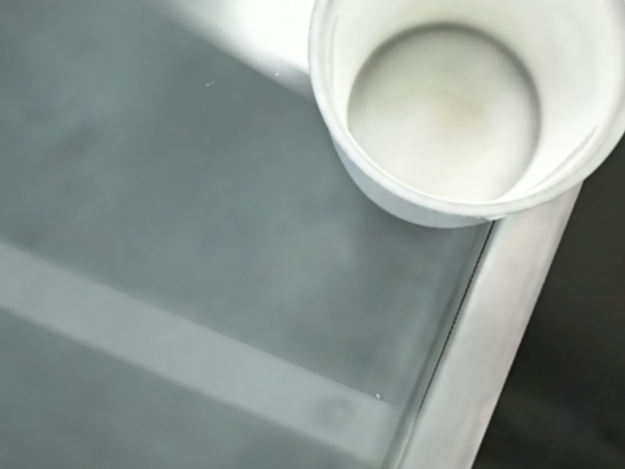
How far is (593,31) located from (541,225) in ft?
0.35

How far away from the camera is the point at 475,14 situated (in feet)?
1.15

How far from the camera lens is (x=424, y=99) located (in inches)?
14.37

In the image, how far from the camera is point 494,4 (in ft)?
1.10

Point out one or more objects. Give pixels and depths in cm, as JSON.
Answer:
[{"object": "white mug", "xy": [492, 68], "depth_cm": 36.4}]

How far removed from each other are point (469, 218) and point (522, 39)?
100mm

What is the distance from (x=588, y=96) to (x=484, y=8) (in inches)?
2.58

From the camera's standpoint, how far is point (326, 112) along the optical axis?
0.25 metres

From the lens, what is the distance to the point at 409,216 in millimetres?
316

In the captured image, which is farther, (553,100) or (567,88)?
(553,100)

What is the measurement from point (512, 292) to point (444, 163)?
5.7cm

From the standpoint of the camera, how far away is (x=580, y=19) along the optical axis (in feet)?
0.94

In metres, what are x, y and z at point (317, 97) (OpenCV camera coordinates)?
(0.001, -0.036, 0.255)

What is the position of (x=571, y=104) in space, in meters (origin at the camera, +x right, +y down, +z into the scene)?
(0.086, -0.043, 0.316)

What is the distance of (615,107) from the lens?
0.837 feet

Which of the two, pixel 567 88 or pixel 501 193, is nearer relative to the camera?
pixel 567 88

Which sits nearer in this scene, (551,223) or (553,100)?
(553,100)

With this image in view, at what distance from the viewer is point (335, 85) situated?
1.030 ft
